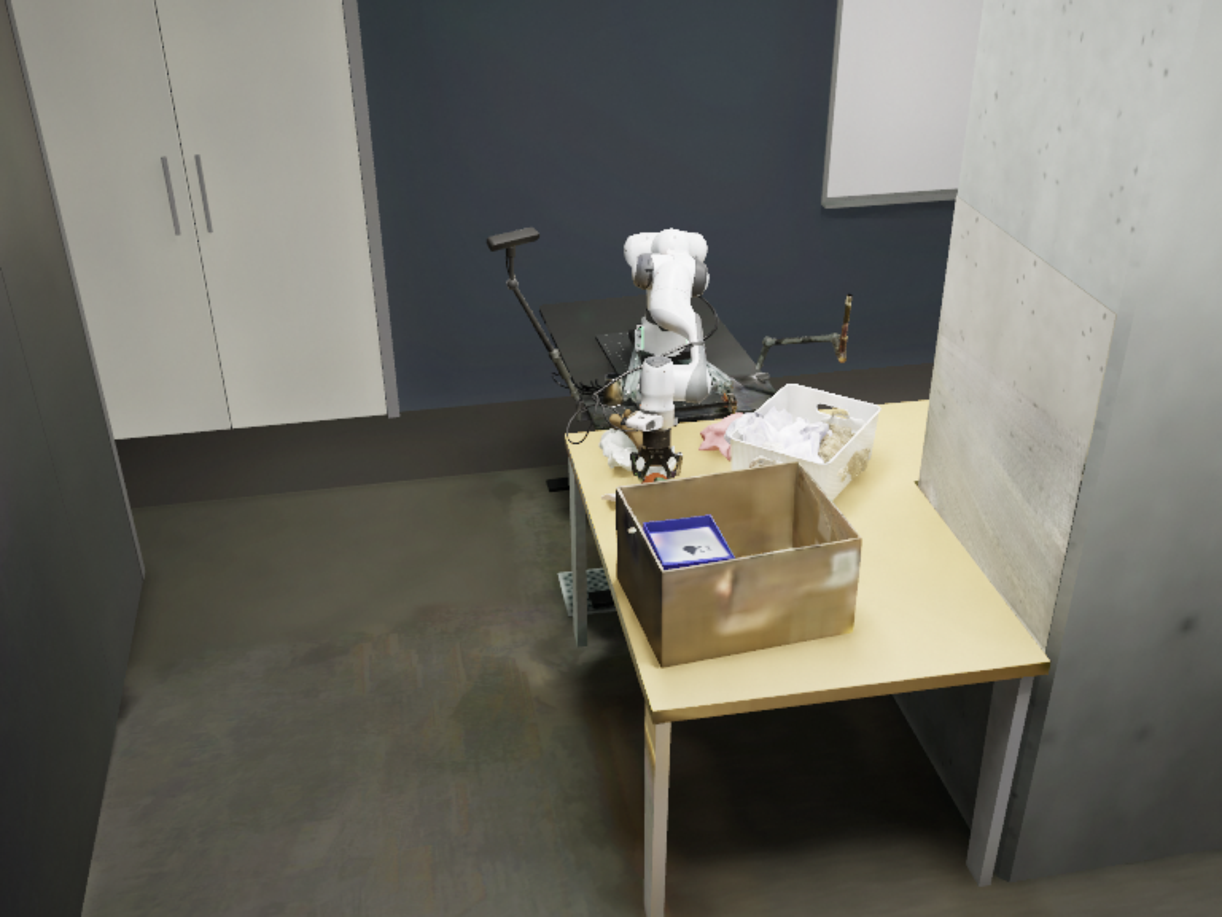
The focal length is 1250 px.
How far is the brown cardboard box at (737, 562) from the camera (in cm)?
303.1
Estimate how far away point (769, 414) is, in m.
3.50
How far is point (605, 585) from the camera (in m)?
4.28
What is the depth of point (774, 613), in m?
2.77
